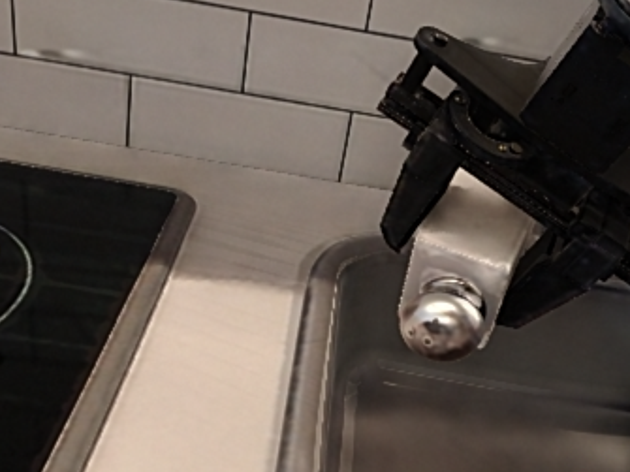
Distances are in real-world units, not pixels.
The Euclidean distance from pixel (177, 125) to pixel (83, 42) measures 0.056 meters.
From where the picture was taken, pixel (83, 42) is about 0.362 meters away.
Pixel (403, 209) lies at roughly 0.237 meters from the camera.
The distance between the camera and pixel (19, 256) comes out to 0.290 meters.
